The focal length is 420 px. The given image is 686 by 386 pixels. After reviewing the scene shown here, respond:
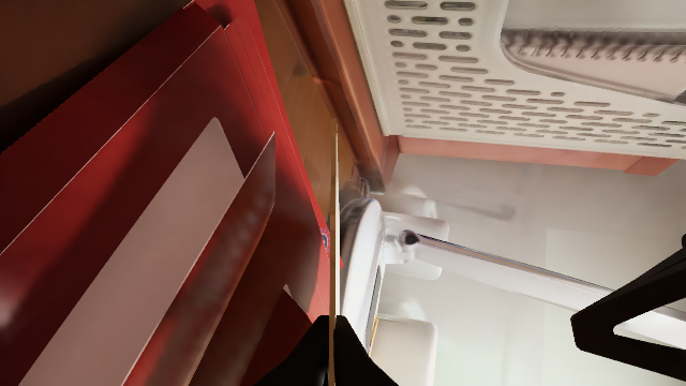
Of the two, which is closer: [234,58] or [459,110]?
[234,58]

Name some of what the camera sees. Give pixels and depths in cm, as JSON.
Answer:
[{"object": "white plastic file tray", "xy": [377, 26], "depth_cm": 25.6}]

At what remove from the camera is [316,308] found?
246mm

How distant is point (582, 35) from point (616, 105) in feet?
0.253

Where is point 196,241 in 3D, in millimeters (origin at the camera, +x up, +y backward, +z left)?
(-18, -154, 54)

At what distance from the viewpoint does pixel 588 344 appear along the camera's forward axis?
0.182 m

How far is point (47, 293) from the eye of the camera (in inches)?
3.16

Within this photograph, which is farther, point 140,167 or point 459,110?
point 459,110

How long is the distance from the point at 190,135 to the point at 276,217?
0.224 ft

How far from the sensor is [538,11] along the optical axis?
9.36 inches

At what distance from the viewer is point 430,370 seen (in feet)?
1.407

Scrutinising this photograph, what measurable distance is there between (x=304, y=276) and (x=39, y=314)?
0.151 metres

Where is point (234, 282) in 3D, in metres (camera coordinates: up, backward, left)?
(-0.028, -0.132, 0.035)

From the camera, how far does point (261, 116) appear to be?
0.561 feet

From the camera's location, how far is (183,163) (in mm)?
142

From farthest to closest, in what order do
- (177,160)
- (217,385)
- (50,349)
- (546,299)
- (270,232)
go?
(546,299)
(270,232)
(217,385)
(177,160)
(50,349)

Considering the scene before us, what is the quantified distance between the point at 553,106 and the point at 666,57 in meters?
0.076

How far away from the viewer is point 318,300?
9.76 inches
